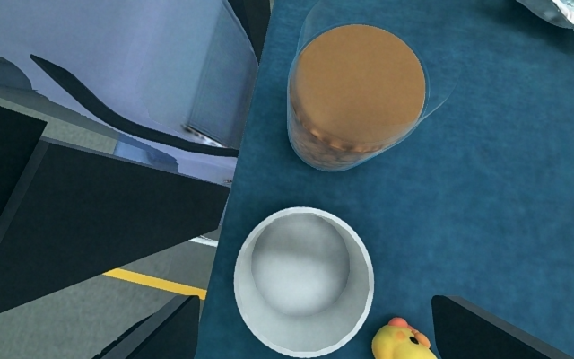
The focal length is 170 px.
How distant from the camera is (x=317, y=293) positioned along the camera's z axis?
0.11m

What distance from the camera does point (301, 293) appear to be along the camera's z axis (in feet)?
0.36

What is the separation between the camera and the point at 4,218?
0.13 m

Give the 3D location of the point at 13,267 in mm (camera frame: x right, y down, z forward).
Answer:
(-217, 70, 135)

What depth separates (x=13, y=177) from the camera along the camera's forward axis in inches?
5.04

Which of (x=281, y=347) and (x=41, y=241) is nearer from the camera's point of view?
(x=281, y=347)

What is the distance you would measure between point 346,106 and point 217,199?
0.47m

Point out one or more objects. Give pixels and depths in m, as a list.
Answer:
- clear jar (395, 65): 0.079 m

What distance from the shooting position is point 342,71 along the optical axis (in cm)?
7.9

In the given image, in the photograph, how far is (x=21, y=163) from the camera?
13.0 cm

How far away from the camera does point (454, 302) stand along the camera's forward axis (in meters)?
0.05

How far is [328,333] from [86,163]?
0.24m

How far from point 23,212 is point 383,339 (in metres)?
0.27

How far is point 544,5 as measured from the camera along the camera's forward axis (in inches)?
5.25

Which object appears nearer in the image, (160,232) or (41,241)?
(41,241)

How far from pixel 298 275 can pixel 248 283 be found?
0.03 m

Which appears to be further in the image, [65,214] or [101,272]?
[101,272]

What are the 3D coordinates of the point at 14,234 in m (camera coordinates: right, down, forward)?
(-0.209, 0.042, 0.130)
